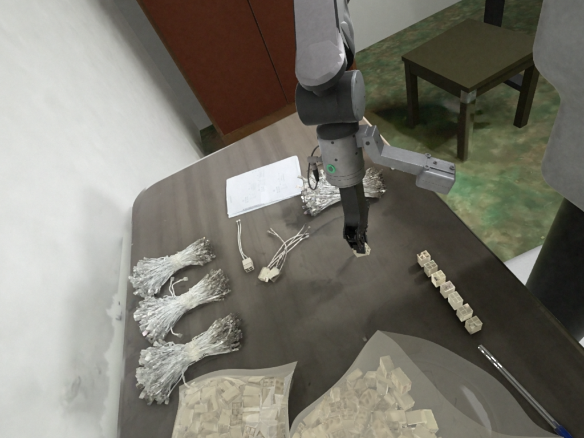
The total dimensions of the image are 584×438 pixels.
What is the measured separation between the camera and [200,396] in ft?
1.644

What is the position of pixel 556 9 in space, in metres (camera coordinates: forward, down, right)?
(0.310, -0.197, 0.249)

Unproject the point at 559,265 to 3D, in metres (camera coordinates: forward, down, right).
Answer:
(0.529, 0.075, 0.430)

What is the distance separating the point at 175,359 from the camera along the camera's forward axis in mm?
593

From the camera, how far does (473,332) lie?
0.496 m

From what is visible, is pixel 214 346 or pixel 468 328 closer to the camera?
pixel 468 328

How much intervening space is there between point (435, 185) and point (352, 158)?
0.365 feet

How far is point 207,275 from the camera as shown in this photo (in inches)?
27.09

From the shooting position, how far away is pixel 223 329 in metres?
0.609

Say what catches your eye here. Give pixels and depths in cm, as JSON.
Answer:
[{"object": "white instruction sheet", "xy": [280, 177], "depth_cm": 85.9}]

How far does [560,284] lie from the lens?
55.1 cm

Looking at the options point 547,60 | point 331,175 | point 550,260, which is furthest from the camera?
point 550,260

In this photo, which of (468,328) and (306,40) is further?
(468,328)

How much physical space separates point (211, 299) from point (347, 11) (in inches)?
22.23

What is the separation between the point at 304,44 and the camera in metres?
0.380

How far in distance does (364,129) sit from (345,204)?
0.384 ft

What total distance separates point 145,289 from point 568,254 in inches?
31.03

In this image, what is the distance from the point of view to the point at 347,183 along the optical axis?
459mm
